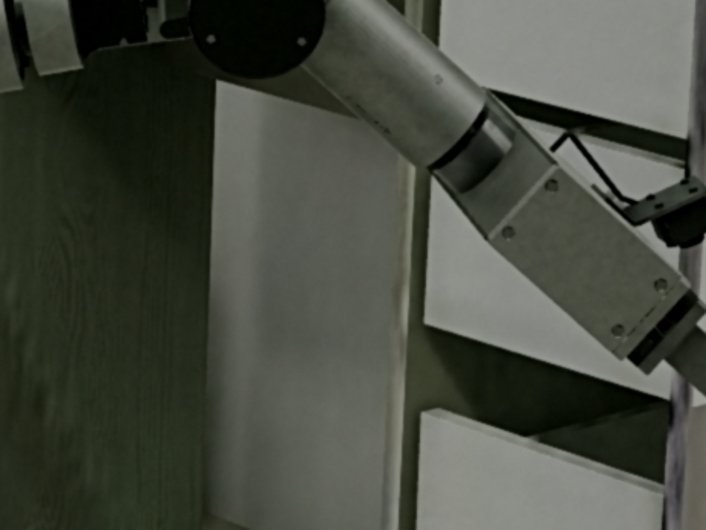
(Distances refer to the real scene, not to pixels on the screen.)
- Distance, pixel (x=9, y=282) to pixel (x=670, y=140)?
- Around 70 cm
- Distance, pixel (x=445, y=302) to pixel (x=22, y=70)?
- Around 78 cm
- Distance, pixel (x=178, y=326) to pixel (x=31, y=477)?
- Around 17 cm
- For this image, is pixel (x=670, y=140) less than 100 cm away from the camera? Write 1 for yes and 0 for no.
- 0
